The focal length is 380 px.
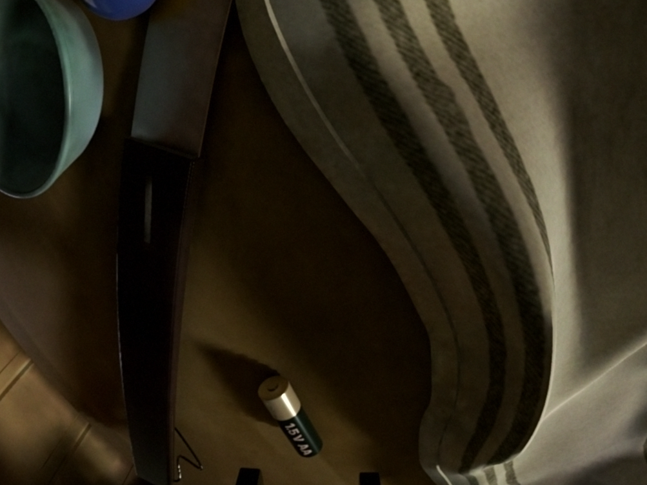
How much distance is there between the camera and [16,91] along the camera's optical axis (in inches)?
4.05

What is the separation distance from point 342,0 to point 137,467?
27.2 centimetres

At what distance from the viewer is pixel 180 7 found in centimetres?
9.2

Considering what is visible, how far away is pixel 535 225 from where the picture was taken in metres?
0.071

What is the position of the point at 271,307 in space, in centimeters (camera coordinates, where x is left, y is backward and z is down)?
(2.0, -14.4, 2.5)

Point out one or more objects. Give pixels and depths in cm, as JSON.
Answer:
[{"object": "battery", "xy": [305, 440], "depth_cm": 16.4}]

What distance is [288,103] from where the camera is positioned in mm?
85

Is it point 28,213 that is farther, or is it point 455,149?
point 28,213

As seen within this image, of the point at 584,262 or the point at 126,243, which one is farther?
the point at 126,243

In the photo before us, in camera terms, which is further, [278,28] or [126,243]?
[126,243]

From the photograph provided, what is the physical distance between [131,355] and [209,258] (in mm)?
63

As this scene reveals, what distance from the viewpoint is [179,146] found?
0.111m

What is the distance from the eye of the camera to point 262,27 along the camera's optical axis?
78 millimetres

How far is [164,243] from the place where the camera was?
0.122 m

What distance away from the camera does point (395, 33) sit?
0.072 m

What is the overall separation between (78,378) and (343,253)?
0.677 ft

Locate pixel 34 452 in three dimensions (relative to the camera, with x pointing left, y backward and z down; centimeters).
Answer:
(24.2, -22.5, 17.8)

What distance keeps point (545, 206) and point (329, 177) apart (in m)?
0.051
